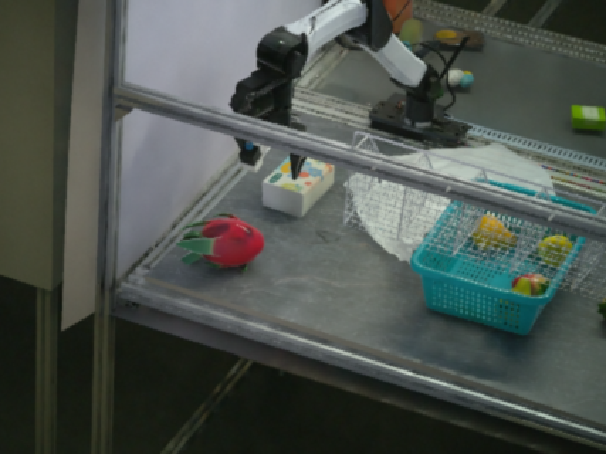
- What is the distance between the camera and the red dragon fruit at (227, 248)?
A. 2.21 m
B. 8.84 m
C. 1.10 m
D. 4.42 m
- D
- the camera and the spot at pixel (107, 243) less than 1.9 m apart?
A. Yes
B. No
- B
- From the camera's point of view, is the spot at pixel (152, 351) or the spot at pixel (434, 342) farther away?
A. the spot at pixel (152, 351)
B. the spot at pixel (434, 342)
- A
